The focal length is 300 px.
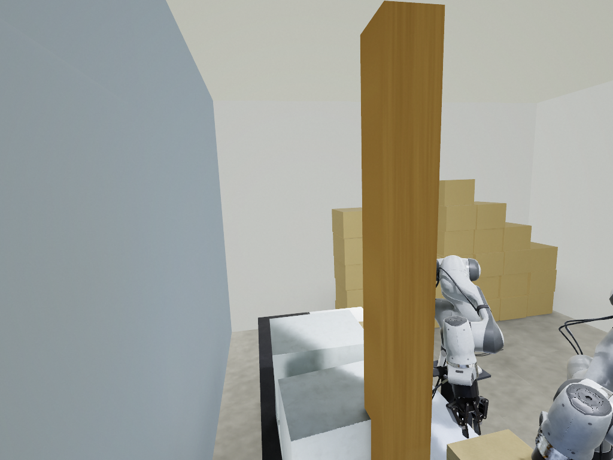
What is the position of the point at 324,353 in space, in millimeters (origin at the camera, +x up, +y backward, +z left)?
(-435, -1045, -62)

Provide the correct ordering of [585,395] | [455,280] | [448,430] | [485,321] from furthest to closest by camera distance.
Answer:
[448,430] → [455,280] → [485,321] → [585,395]

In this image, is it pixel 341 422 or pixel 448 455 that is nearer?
pixel 341 422

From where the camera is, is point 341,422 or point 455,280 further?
point 455,280

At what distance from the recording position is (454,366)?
3.033 ft

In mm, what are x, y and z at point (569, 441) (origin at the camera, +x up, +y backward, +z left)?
(-432, -606, -537)

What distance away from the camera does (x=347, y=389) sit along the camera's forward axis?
86.9cm

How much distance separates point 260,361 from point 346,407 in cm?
110.7

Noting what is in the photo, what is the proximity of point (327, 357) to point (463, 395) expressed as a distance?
0.434m

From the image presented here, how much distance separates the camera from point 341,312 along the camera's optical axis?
131.9 cm

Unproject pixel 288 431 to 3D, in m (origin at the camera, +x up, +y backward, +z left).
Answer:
(-0.490, -0.723, 0.043)

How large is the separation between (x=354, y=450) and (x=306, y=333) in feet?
1.476

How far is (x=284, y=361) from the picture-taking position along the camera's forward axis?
1.028 m

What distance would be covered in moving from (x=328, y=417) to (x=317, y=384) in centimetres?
14.6

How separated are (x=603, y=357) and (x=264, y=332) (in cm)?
175.1

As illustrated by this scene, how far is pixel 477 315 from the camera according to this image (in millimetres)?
1446

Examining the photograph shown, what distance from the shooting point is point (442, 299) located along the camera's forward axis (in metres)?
1.564

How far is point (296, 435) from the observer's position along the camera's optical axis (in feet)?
2.321

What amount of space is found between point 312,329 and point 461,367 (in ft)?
1.727

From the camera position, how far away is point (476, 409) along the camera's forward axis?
3.026 ft

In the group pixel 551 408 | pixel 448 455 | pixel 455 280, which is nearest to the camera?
pixel 551 408

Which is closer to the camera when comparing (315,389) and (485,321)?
(315,389)

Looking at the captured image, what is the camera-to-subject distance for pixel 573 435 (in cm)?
59.7
